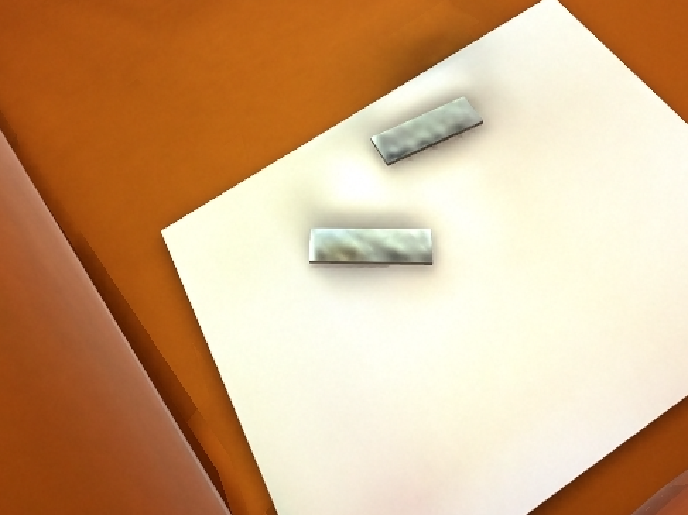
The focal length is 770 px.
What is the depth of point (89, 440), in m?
0.239
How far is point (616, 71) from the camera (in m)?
0.434
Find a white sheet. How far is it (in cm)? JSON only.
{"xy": [586, 240], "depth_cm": 38.0}
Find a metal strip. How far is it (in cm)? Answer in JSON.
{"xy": [389, 250], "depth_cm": 39.3}
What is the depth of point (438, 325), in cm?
36.9
